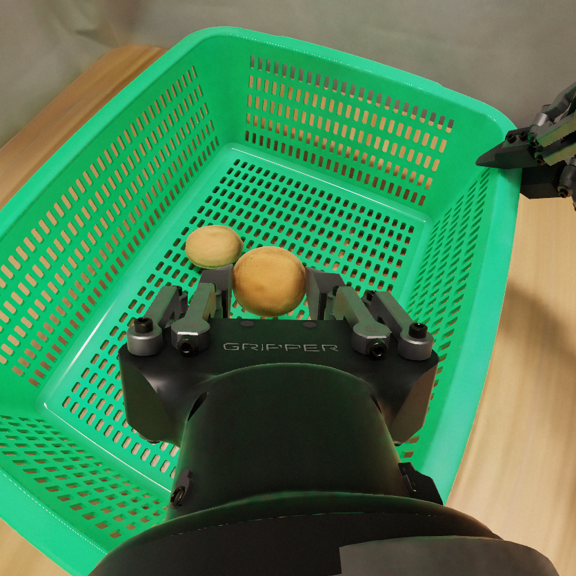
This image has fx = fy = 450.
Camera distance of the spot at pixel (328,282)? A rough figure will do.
0.19 m, roughly.

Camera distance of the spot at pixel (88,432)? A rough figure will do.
0.25 m, roughly.

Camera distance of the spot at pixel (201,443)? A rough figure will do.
0.08 m, roughly.

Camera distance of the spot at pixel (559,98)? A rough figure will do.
0.18 m, roughly.

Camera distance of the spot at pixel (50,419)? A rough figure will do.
0.25 m, roughly.

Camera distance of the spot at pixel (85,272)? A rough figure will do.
0.27 m, roughly.

